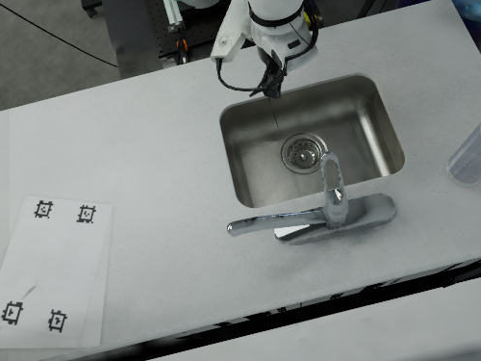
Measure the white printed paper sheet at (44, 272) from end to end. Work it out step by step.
Actual size ≈ 27.6 cm
Endpoints: (30, 331), (63, 200)
Size in pixels = √((63 - 30)² + (331 - 200)²) = 135 px
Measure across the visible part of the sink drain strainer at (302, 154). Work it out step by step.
Actual size ≈ 8.1 cm
Endpoints: (288, 154), (319, 154)
Size in pixels = 319 - 288 = 31 px
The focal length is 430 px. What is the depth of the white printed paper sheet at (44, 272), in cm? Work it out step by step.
Depth = focal length × actual size / size in pixels = 430 × 27.6 / 135 = 87.9 cm
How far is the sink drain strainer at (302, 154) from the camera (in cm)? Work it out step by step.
Depth = focal length × actual size / size in pixels = 430 × 8.1 / 31 = 112.4 cm
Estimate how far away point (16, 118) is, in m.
1.070
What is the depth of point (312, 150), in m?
1.144
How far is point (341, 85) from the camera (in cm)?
107.1
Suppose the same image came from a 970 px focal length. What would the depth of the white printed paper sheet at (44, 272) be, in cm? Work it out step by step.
Depth = focal length × actual size / size in pixels = 970 × 27.6 / 135 = 198.3 cm
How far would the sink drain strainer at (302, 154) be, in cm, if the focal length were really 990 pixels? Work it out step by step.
Depth = focal length × actual size / size in pixels = 990 × 8.1 / 31 = 258.7 cm
